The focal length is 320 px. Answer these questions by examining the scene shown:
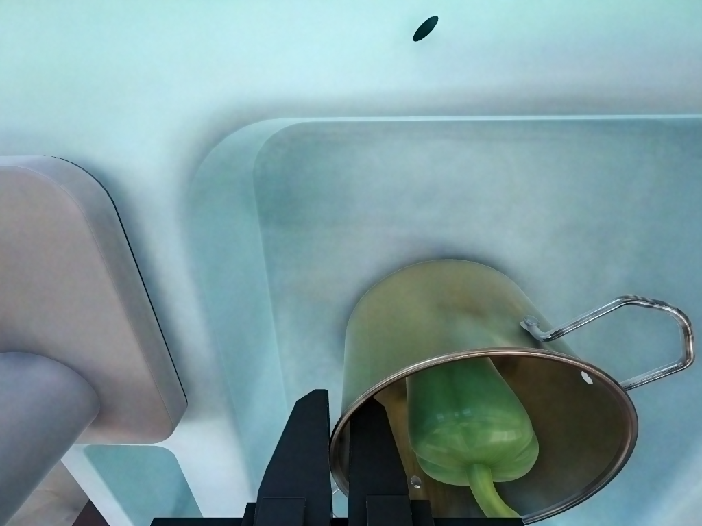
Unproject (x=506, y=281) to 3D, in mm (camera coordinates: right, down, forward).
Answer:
(64, 7, 131)

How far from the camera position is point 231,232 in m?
0.10

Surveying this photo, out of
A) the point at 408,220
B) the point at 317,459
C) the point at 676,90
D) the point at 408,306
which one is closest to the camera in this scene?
the point at 676,90

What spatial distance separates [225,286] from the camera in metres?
0.10

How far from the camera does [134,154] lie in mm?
68

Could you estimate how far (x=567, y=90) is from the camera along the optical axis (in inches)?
2.40

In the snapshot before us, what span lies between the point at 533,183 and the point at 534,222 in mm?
17

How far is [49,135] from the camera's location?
0.217ft

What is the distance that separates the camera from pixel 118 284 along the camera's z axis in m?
0.07

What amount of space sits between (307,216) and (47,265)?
0.08 metres

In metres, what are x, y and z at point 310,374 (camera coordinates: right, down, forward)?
(-0.023, 0.063, 0.179)

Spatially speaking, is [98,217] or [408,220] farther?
[408,220]

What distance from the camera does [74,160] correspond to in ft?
0.22

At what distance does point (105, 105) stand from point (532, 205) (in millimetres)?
141

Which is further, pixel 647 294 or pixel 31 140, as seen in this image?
pixel 647 294

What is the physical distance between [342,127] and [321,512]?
119mm

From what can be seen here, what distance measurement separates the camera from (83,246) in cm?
6.8
